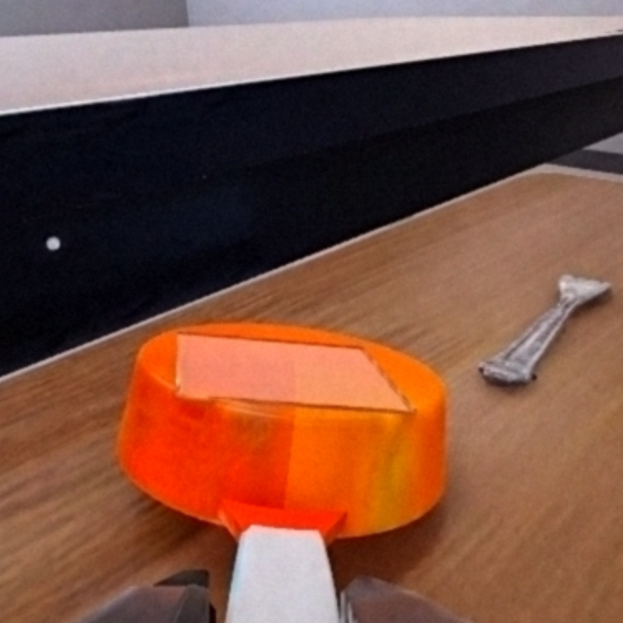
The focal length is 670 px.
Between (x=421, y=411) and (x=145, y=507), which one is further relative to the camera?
(x=145, y=507)

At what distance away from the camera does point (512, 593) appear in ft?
0.526

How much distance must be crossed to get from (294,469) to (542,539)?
2.96 inches

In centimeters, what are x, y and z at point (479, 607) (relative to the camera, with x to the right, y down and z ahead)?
(3.9, 6.9, 15.7)

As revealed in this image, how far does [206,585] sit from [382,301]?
0.221 m

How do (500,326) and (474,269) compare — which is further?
(474,269)

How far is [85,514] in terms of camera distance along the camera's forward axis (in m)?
0.191

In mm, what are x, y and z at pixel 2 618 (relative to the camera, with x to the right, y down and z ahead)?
(-74, 73, 159)

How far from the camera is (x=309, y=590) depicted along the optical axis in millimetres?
116

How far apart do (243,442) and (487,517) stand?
0.079 m

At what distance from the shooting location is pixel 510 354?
25.7 centimetres

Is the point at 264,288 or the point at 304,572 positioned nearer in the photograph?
the point at 304,572

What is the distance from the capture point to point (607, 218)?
0.410 meters

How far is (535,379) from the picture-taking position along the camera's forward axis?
245mm

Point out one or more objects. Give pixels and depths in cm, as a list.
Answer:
- orange pot (250, 411): 14.6 cm
- grey fork (535, 348): 26.2 cm

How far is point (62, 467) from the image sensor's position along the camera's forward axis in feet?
0.692

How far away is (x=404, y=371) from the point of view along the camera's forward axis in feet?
0.625

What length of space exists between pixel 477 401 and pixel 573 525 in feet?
0.206
